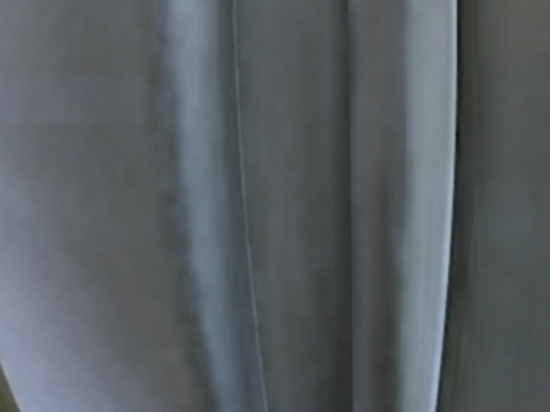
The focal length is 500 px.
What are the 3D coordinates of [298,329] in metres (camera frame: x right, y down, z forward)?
(0.003, 0.016, 0.063)

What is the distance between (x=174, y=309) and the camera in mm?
60

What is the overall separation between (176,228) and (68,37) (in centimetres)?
2.7

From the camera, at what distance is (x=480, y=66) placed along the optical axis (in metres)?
0.073

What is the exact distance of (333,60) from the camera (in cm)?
5.1

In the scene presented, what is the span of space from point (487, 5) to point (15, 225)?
0.277 feet

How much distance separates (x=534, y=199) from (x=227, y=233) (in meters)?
0.051

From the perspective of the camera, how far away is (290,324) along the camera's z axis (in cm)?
6.3

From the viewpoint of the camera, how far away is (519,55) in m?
0.070

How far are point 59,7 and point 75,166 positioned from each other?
20mm

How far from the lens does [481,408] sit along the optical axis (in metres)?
0.092

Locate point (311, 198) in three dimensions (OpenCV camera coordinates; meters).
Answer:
(0.004, -0.001, 0.056)

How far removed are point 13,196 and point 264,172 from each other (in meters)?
0.044

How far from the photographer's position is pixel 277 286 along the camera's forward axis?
62mm

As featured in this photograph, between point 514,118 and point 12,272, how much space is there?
0.091 meters

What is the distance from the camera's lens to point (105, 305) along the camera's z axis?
68 millimetres

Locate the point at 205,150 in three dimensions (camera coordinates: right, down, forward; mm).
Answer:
(-8, -6, 57)

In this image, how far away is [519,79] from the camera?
0.071 m
